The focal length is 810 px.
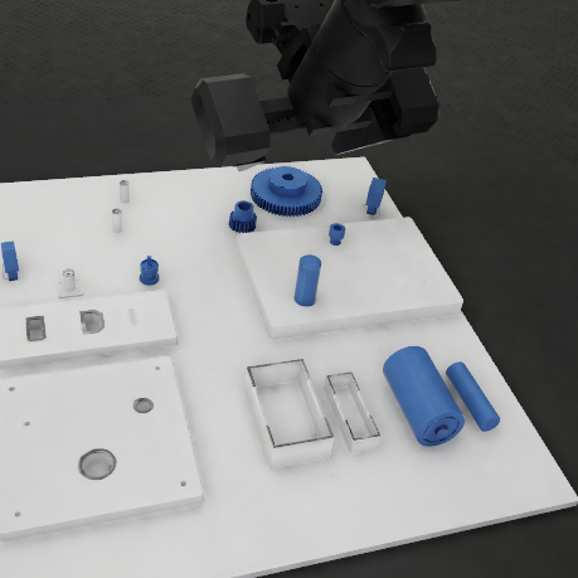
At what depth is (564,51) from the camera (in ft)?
3.330

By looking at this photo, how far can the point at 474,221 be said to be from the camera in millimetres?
721

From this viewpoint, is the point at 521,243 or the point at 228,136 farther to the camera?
the point at 521,243

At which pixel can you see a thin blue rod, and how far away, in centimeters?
(464, 387), 54.5 centimeters

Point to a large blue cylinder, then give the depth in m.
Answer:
(411, 391), 0.517 m

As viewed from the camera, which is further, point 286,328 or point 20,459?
point 286,328

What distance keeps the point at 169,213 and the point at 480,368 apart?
279 millimetres

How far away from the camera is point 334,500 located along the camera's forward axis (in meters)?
0.485

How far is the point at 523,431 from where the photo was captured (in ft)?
1.767

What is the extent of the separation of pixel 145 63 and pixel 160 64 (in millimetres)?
16

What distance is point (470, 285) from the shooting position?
65.4 centimetres

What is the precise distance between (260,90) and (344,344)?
14.94 inches

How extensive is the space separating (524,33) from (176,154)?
543 millimetres

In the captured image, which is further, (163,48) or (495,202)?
(163,48)

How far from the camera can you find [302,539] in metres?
0.464

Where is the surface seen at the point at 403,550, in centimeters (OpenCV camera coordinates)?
(6.6, 15.0, 47.2)

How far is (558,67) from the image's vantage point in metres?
0.977

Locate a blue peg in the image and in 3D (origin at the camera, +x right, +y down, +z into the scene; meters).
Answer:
(306, 267), at (0.012, -0.015, 0.563)

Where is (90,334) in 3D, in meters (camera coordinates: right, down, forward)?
(-0.134, 0.030, 0.552)

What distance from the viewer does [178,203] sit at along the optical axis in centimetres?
68.4
